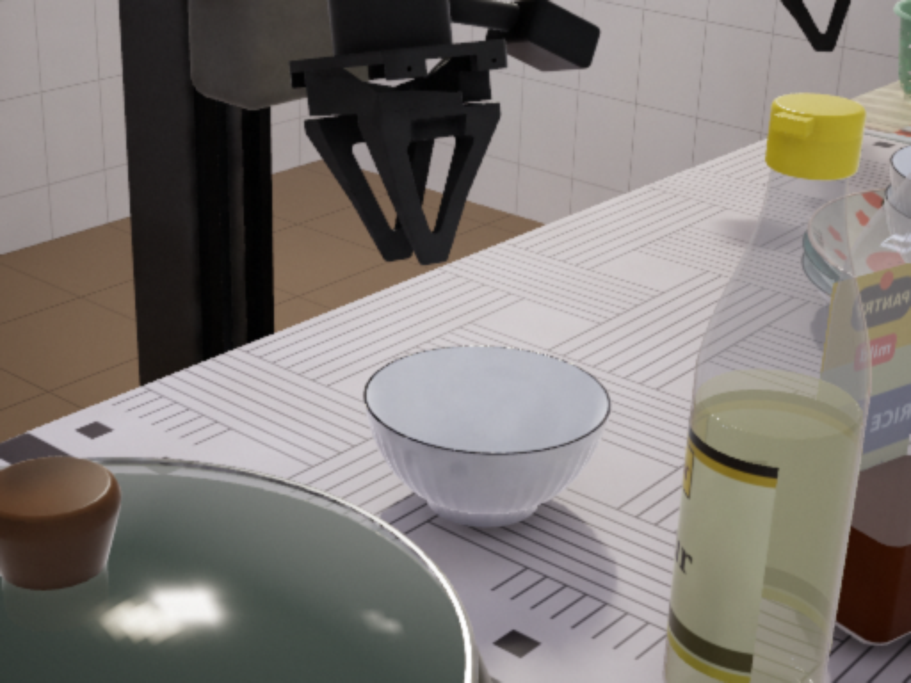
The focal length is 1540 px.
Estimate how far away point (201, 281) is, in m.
1.51
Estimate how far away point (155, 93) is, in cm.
146.2
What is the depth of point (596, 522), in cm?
73.4
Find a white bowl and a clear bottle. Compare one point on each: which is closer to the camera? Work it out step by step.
White bowl: at (493, 443), depth ≈ 76.9 cm
Clear bottle: at (742, 562), depth ≈ 55.1 cm
Compare the depths: 55.1 < 76.9
Closer to the camera: clear bottle
